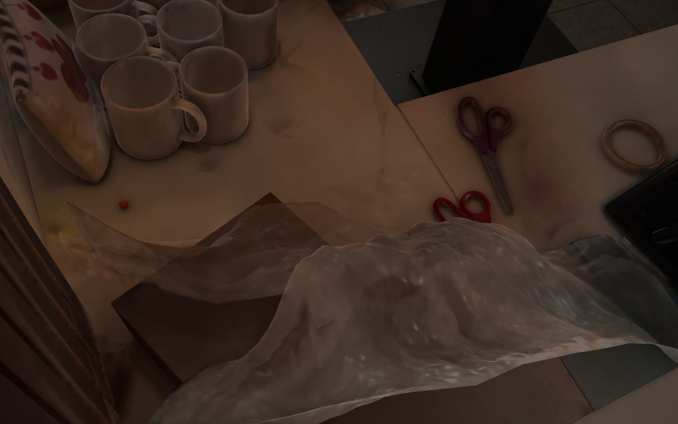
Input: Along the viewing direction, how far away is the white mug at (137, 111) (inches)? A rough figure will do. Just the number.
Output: 27
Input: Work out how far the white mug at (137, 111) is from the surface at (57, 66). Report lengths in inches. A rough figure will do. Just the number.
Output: 4
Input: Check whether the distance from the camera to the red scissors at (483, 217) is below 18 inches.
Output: no
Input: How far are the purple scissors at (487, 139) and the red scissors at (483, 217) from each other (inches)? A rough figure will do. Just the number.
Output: 5
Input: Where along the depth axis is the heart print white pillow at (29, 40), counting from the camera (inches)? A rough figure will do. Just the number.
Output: 25
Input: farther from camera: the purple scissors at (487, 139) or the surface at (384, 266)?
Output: purple scissors at (487, 139)
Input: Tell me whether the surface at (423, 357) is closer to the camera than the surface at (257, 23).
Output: yes
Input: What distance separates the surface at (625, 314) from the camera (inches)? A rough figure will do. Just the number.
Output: 27
